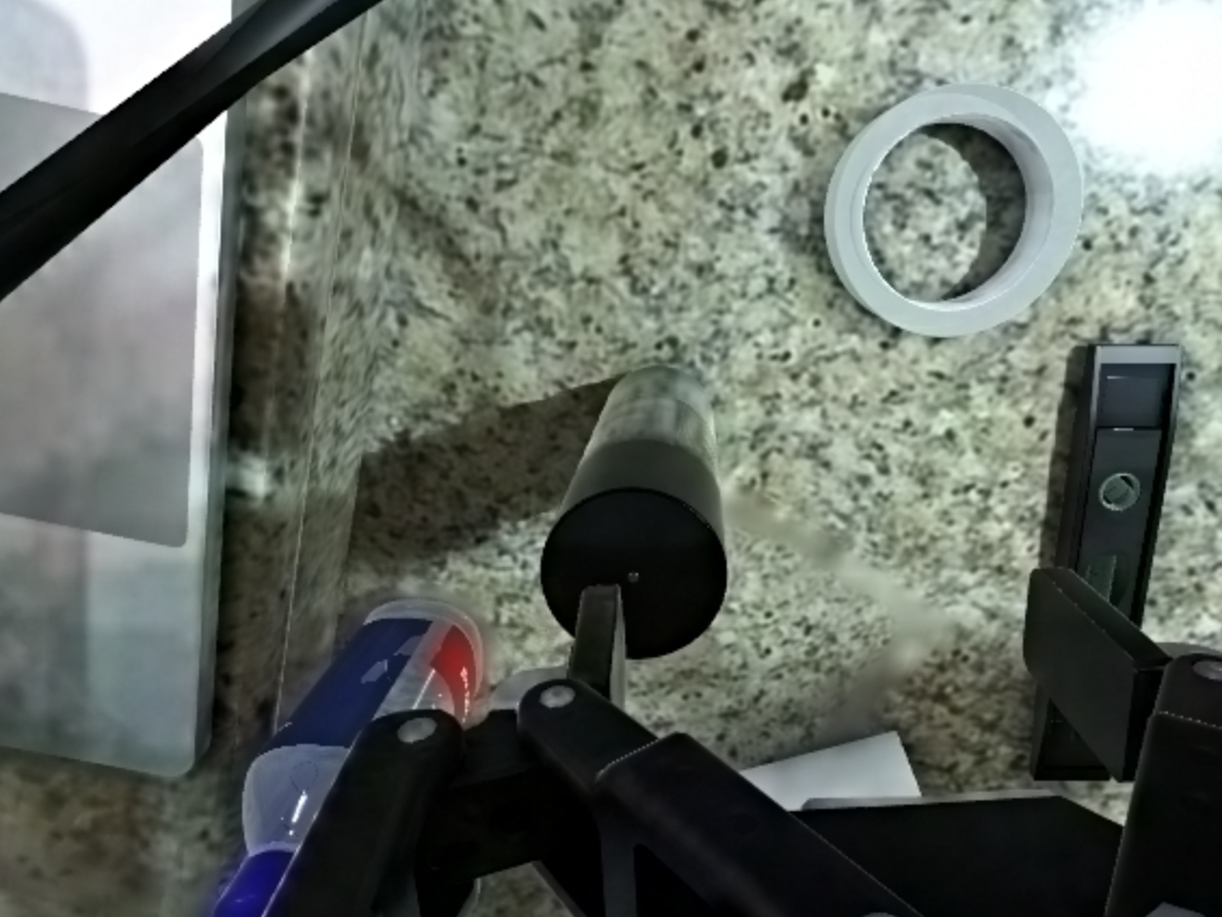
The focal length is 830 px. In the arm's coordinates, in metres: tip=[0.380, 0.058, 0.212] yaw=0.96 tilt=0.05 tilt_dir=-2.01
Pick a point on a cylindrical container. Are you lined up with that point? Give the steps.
Cylindrical container: pixel (641, 414)
Where the gripper would land: (747, 378)
Offset right in the image ~ -0.043 m
Offset up in the image ~ 0.008 m (as if seen from straight overhead; perspective puts the point's pixel below the landing spot)
Image right, in the arm's axes = (cos(yaw), sin(yaw)) = (cos(0.96), sin(0.96)) = (0.574, 0.819)
Image up, in the arm's axes = (-sin(yaw), cos(yaw)) = (-0.819, 0.574)
Move = offset right * image right + offset up * image up = -0.043 * (0.574, 0.819) + 0.008 * (-0.819, 0.574) = (-0.031, -0.031) m
Target = tip + move = (0.380, 0.058) + (-0.031, -0.031) = (0.349, 0.027) m
Distance to move = sqrt((-0.031)**2 + (-0.031)**2) = 0.044 m
Lined up (within 0.02 m)? 0.044 >= 0.02, so no
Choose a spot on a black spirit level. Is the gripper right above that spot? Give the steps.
Black spirit level: pixel (1091, 526)
Where the gripper would land: (747, 378)
Offset right in the image ~ 0.159 m
Offset up in the image ~ -0.070 m
Image right, in the arm's axes = (cos(yaw), sin(yaw)) = (cos(0.96), sin(0.96)) = (0.574, 0.819)
Image up, in the arm's axes = (-sin(yaw), cos(yaw)) = (-0.819, 0.574)
Move = offset right * image right + offset up * image up = 0.159 * (0.574, 0.819) + (-0.070) * (-0.819, 0.574) = (0.149, 0.090) m
Target = tip + move = (0.380, 0.058) + (0.149, 0.090) = (0.529, 0.148) m
Distance to move = sqrt(0.149**2 + 0.090**2) = 0.174 m
Lined up (within 0.02 m)? 0.174 >= 0.02, so no
